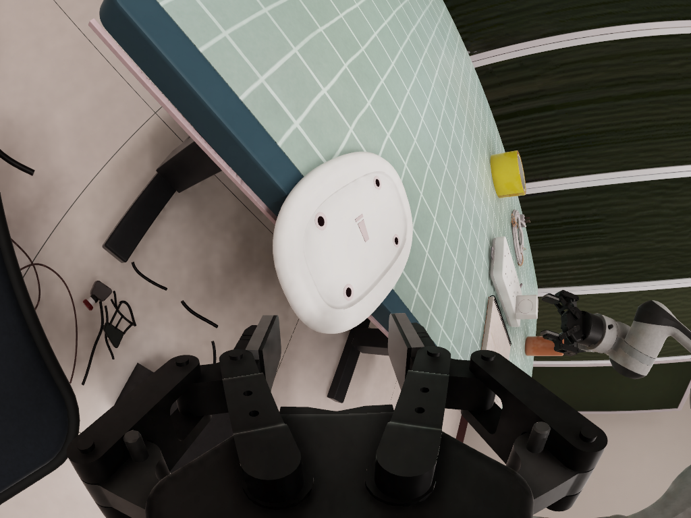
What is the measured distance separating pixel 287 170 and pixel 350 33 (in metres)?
0.171

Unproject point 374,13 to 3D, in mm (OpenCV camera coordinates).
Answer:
(32, -270, 306)

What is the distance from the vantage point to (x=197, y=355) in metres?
0.856

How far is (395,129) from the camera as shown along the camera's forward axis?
31.2cm

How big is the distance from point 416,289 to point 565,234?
4.481 ft

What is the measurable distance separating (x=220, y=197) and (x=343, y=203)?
0.835 metres

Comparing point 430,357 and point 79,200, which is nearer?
point 430,357

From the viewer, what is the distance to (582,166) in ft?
3.670

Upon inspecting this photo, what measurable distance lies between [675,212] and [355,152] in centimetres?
157.6

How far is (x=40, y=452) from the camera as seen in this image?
0.222m

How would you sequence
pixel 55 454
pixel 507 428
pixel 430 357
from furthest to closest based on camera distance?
pixel 55 454, pixel 430 357, pixel 507 428

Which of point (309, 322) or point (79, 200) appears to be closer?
point (309, 322)

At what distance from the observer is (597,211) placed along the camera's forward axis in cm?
117.5

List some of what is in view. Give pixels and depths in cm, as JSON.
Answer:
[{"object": "yellow tape roll", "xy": [505, 185], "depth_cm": 64.7}, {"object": "spiral notebook", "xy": [499, 343], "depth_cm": 56.9}, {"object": "white plug", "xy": [525, 307], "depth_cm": 61.6}, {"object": "coiled cable", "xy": [519, 260], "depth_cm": 82.4}]

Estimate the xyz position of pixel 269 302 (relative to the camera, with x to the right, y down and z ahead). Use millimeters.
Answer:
(-247, 142, 1084)

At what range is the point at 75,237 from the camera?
61.3 centimetres

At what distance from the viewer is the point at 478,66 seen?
1.107 meters

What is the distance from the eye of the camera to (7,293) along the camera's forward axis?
0.230 m
